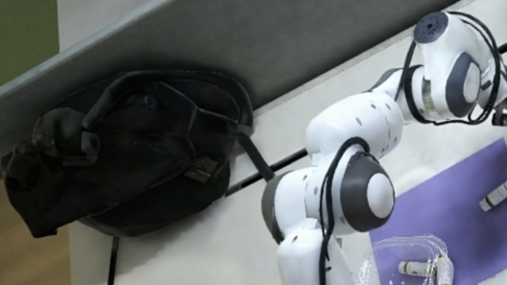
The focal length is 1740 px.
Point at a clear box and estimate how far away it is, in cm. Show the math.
Location: (391, 277)
Edge pixels: (358, 280), (453, 275)
Apparent size = sqrt((453 - 358)^2 + (280 - 275)^2) = 95 px
Real size ≈ 17.8 cm
Depth = focal length * real size / apparent size = 1740 * 17.8 / 95 = 326.0 cm
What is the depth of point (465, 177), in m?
3.303
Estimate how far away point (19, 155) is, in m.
3.464
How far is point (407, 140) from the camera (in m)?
3.421
